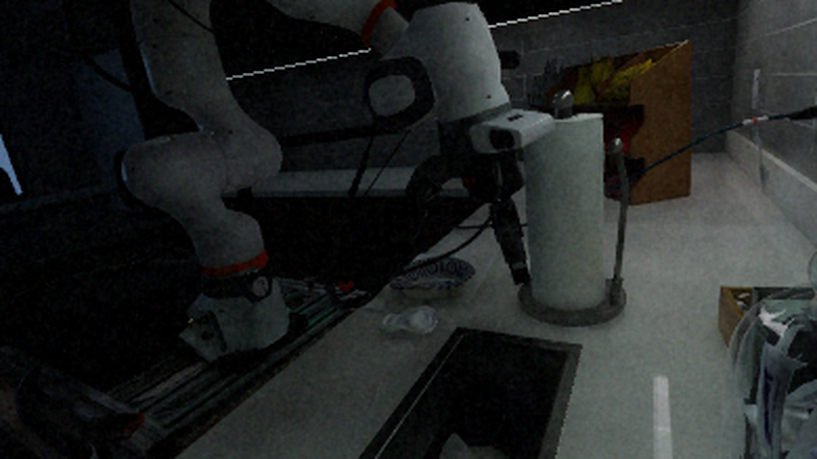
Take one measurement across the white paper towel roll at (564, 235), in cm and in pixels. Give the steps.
True span ≈ 28.1 cm
Edges: (564, 119), (564, 309)
Apparent span = 309 - 119 = 190 px
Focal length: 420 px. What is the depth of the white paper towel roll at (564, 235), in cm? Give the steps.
Depth = focal length × true span / apparent span = 420 × 28.1 / 190 = 62.1 cm
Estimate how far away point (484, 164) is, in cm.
50.2
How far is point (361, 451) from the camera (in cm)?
44.8
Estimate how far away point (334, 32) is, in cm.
200.8
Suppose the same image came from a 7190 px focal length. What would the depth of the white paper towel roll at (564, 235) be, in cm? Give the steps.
Depth = focal length × true span / apparent span = 7190 × 28.1 / 190 = 1063.4 cm
